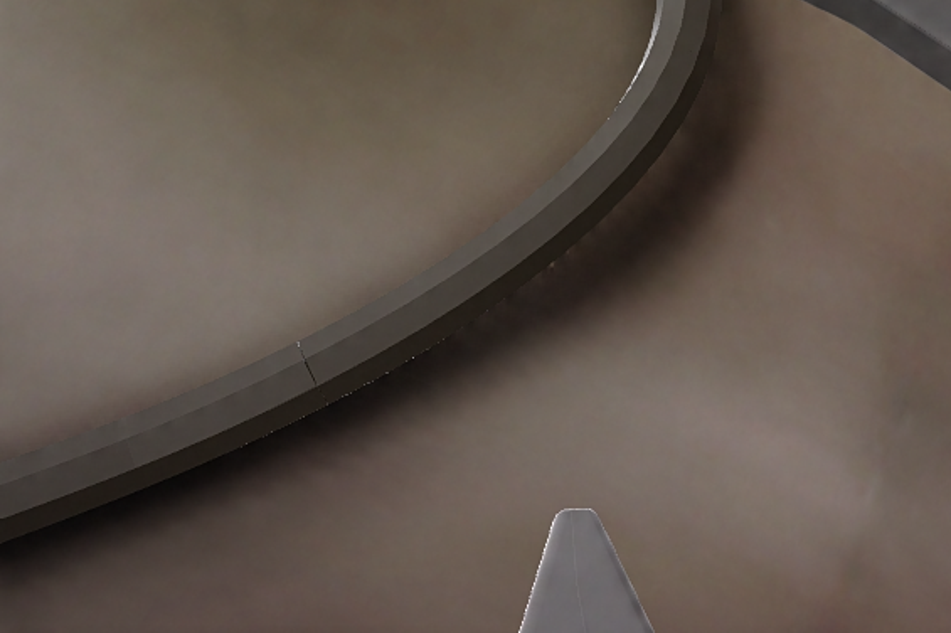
* **the spot at pixel [613, 125] sideways distance from gripper:** 1.2 cm to the right
* **the spot at pixel [228, 436] sideways distance from gripper:** 6.4 cm to the left
* **TCP to the spot at pixel [228, 436] along tool axis:** 5.1 cm
* **forward reach from the fingertips to the spot at pixel [613, 125]:** 10.3 cm
